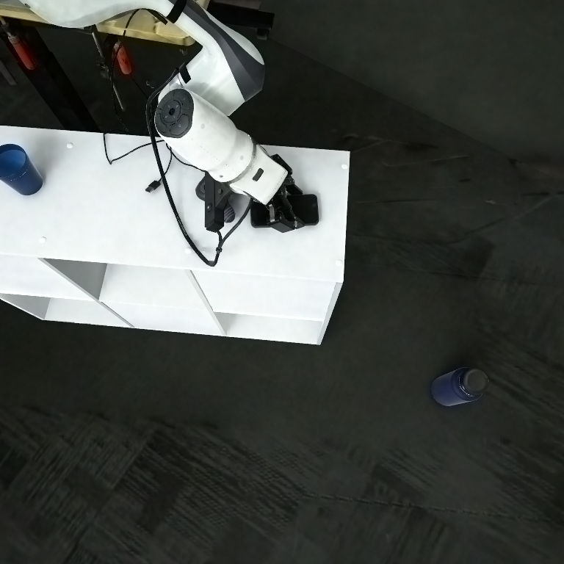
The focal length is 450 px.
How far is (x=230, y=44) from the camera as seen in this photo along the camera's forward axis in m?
0.638

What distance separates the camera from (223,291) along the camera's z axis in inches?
39.76

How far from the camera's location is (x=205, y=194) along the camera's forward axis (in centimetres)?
80.6

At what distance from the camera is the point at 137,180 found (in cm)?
94.4

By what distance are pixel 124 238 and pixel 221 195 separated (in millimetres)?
255

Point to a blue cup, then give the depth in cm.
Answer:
(19, 161), 91.8 cm

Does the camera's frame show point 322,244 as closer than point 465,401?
Yes

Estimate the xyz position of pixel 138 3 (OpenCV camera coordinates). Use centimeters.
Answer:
(-18.4, -35.7, 57.6)

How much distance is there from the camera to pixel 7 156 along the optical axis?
0.896 metres

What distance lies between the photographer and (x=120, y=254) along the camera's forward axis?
887mm

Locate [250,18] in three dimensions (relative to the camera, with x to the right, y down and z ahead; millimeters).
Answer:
(-126, -1040, 1776)

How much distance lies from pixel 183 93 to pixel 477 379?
3.262 ft

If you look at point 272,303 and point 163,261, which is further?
point 272,303

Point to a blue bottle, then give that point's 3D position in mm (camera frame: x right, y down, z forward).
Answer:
[474,380], at (500, 255, 1171)

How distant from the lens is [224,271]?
2.883 feet

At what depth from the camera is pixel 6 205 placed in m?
0.926

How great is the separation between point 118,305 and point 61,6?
2.613 feet

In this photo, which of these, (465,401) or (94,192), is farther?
(465,401)

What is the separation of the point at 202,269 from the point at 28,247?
0.352m
